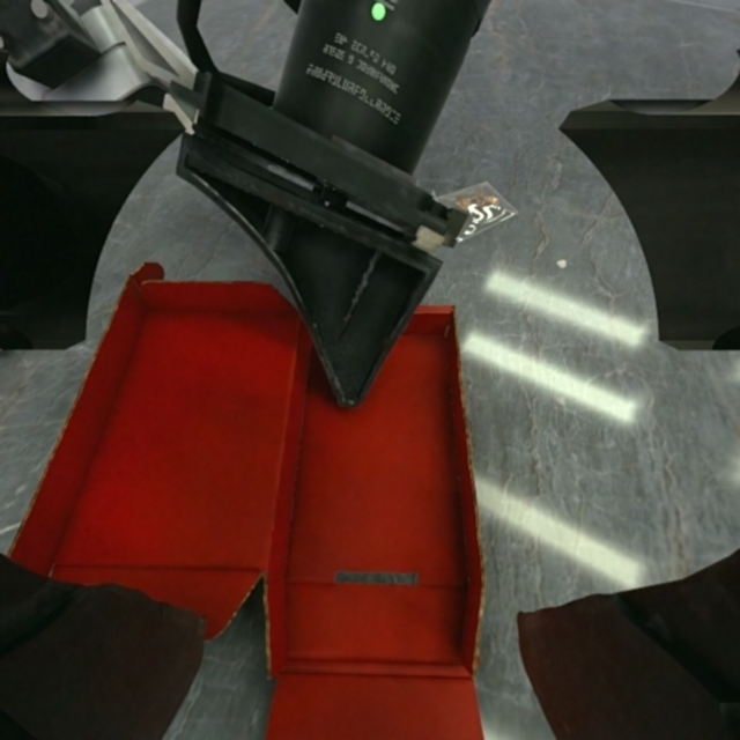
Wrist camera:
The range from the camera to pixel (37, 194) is 0.5 inches.
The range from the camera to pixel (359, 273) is 5.8 inches.
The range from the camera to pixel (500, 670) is 5.3 inches.
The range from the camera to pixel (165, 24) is 15.3 inches.
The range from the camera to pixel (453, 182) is 10.4 inches.
